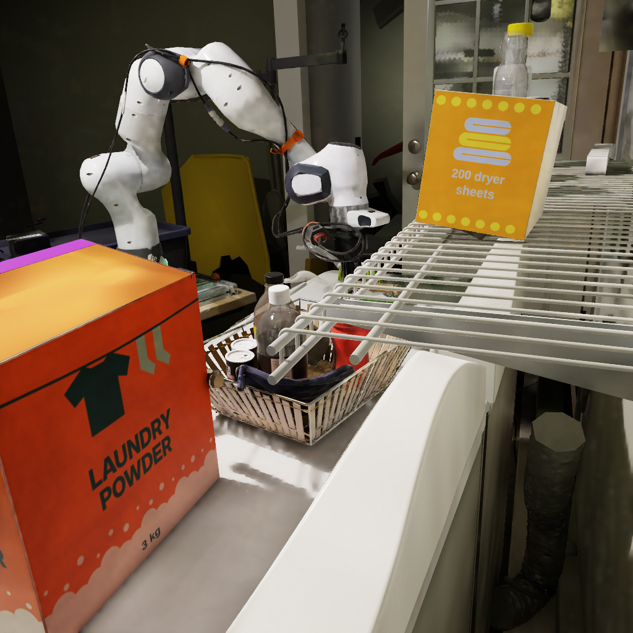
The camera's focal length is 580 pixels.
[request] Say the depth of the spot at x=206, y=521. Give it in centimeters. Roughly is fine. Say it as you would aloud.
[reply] Sixty-five centimetres.
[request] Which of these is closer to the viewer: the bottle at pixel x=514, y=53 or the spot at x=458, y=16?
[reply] The bottle at pixel x=514, y=53.
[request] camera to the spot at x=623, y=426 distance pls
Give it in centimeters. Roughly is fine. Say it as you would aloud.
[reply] One hundred fourteen centimetres.
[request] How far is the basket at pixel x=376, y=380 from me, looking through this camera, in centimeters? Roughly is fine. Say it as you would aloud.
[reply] Eighty-eight centimetres.
